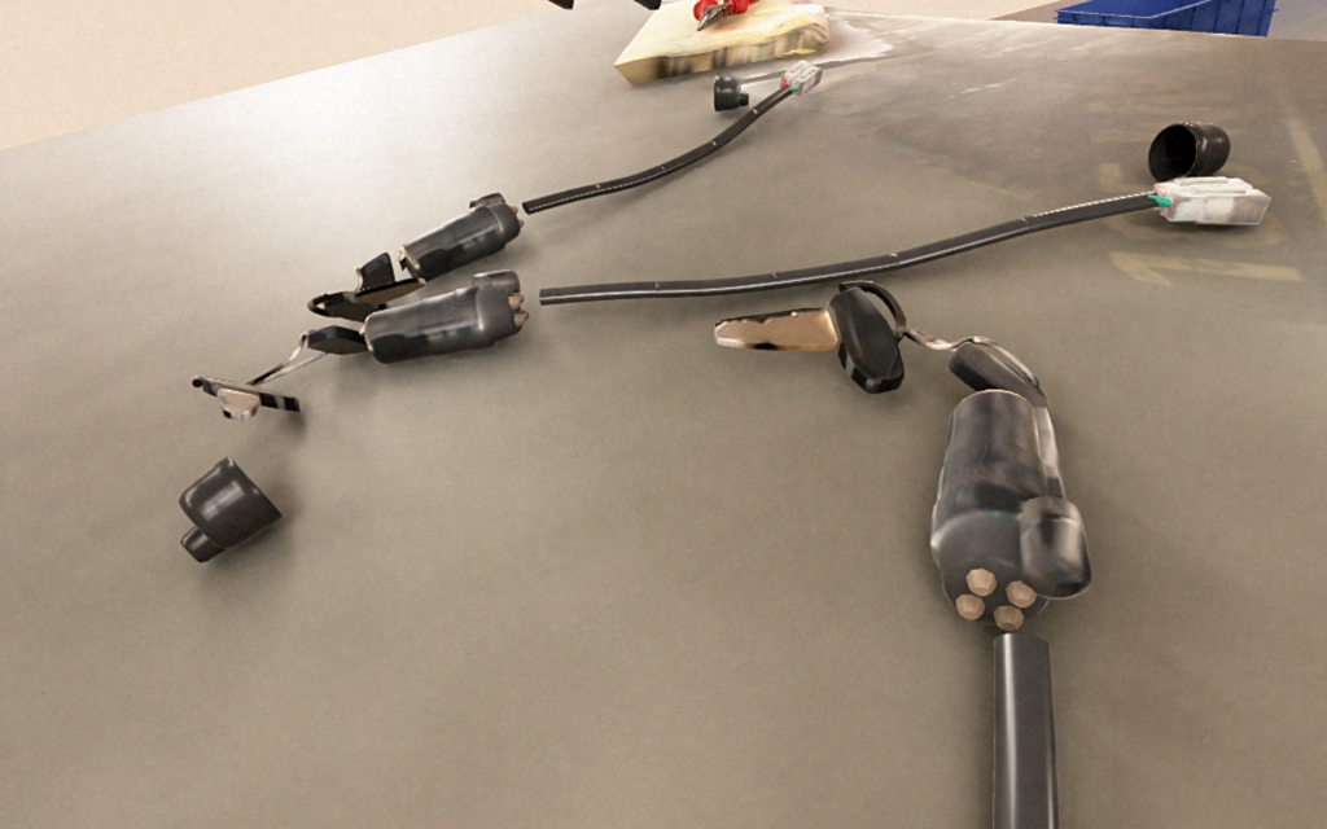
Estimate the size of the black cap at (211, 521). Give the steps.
Real size ≈ 2.1 cm
Edges: (182, 545), (255, 485)
Size in pixels = √((255 - 182)² + (545 - 485)²) = 94 px
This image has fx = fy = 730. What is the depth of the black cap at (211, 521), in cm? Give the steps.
Depth = focal length × real size / size in pixels = 730 × 2.1 / 94 = 16.3 cm
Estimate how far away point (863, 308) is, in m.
0.18
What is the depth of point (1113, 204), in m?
0.21
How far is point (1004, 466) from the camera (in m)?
0.12
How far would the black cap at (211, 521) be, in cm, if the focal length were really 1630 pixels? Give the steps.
Depth = focal length × real size / size in pixels = 1630 × 2.1 / 94 = 36.4 cm
